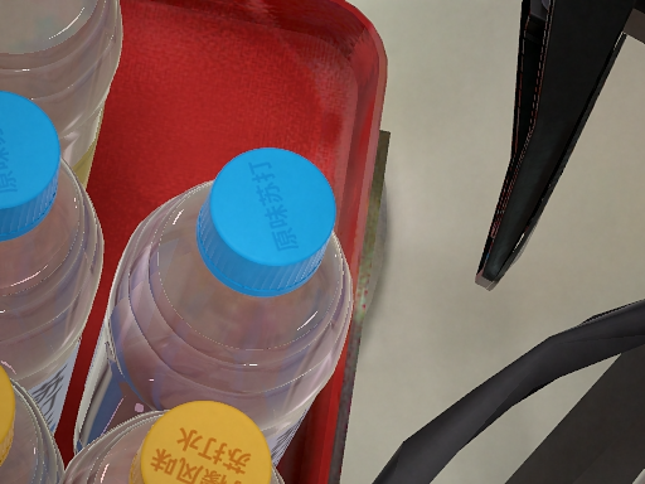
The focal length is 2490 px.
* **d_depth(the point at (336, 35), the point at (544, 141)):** 286 mm
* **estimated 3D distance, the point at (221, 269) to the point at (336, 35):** 250 mm
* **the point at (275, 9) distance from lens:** 817 mm
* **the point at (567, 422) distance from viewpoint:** 1302 mm
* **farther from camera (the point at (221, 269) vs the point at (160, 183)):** The point at (160, 183)
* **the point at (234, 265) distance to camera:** 578 mm
